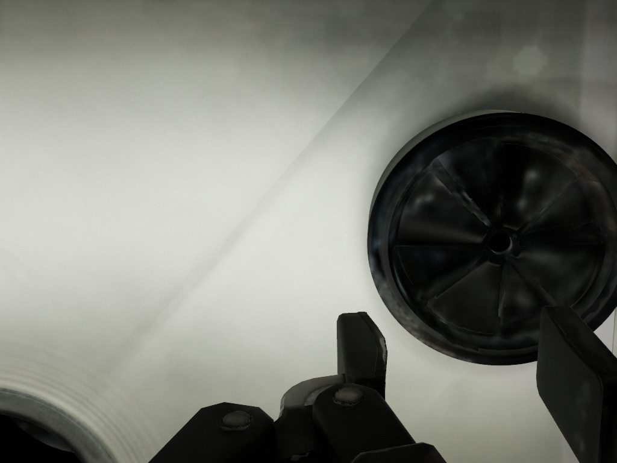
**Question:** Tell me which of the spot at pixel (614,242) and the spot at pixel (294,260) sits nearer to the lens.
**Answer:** Between the spot at pixel (614,242) and the spot at pixel (294,260), the one closer to the camera is the spot at pixel (614,242).

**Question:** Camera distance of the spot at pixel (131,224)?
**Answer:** The camera's distance to the spot at pixel (131,224) comes out to 10.7 inches.

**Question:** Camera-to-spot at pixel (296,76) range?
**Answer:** In camera coordinates, the spot at pixel (296,76) has a depth of 10.1 inches.

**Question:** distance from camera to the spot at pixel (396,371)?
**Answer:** The distance from the camera to the spot at pixel (396,371) is 11.3 inches.

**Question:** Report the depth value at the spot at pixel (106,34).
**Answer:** Judging by eye, the spot at pixel (106,34) is 9.9 inches from the camera.

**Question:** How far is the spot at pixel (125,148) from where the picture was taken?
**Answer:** The estimated depth of the spot at pixel (125,148) from the camera is 10.4 inches.

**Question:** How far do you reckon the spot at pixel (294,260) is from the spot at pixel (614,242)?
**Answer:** The segment joining the spot at pixel (294,260) and the spot at pixel (614,242) has a length of 4.4 inches.

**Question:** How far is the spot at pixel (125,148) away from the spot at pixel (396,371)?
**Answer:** The distance of the spot at pixel (125,148) from the spot at pixel (396,371) is about 5.3 inches.

